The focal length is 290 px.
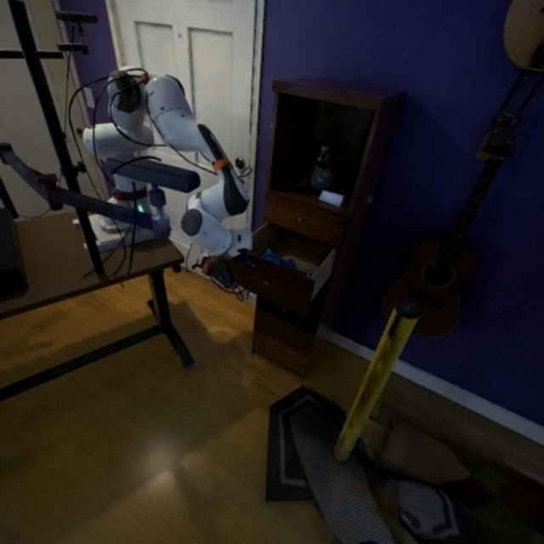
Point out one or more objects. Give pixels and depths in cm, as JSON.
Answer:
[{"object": "cabinet bottom drawer", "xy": [263, 347], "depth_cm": 175.5}, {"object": "wooden cabinet", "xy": [331, 104], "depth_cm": 129.0}, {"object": "cabinet top drawer", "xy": [334, 228], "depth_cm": 113.4}, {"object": "brown acoustic guitar", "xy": [443, 282], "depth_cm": 130.4}, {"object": "yellow post", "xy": [407, 312], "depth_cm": 83.9}]

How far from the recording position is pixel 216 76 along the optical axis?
1.536 m

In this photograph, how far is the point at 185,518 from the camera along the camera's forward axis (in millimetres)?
1221

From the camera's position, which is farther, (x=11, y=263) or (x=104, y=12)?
(x=104, y=12)

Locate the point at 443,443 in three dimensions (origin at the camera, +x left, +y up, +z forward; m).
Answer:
(-0.906, -0.906, 1.559)

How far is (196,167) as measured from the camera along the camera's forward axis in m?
1.882

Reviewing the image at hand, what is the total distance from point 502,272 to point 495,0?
987 millimetres

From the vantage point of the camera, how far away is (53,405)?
1.528 m

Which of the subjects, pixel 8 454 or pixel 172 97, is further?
pixel 8 454

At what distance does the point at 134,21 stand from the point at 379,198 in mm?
1617

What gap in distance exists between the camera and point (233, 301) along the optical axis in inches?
88.69

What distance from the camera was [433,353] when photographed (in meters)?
1.692

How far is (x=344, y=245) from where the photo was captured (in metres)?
1.214

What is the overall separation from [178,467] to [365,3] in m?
2.059

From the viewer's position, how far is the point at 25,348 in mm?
1768

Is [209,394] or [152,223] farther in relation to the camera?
[209,394]

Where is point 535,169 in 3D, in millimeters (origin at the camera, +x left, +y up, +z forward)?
(-966, 375, 1078)

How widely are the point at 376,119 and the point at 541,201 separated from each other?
0.761 metres
